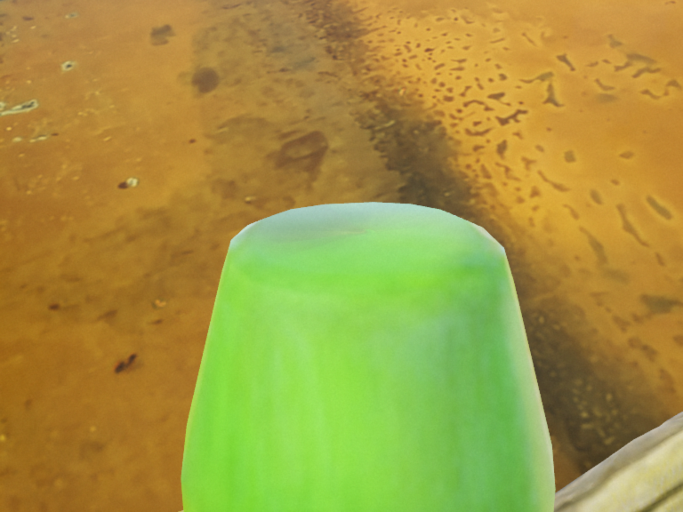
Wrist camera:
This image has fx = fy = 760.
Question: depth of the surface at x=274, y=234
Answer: 0.064 meters.

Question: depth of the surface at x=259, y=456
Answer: 0.056 meters.

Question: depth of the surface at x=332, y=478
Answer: 0.055 meters.

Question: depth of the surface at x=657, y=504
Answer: 0.168 meters.

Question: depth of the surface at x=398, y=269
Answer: 0.056 meters.

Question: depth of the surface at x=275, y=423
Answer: 0.055 meters.

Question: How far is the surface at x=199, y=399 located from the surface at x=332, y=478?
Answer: 0.015 meters.

